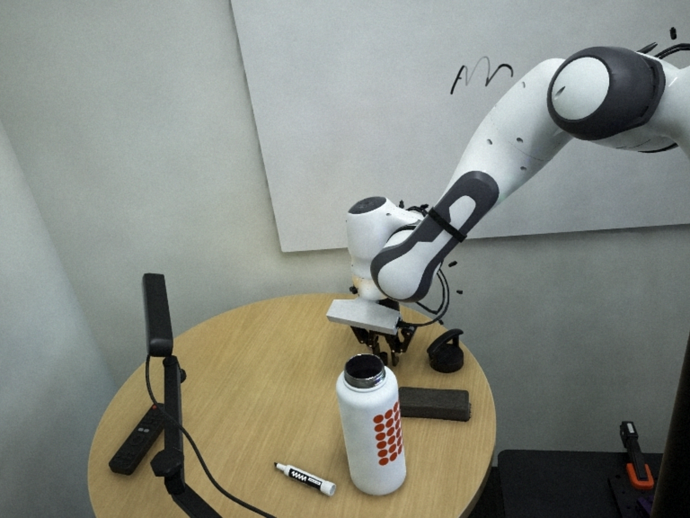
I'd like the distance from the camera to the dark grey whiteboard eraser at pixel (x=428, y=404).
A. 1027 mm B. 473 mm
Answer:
A
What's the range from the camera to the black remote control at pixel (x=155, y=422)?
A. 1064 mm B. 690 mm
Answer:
A
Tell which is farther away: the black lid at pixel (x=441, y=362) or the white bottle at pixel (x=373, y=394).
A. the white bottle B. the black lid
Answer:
B
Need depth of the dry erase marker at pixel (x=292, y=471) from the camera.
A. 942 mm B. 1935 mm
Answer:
A
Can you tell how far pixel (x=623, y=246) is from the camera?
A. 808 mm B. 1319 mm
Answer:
B
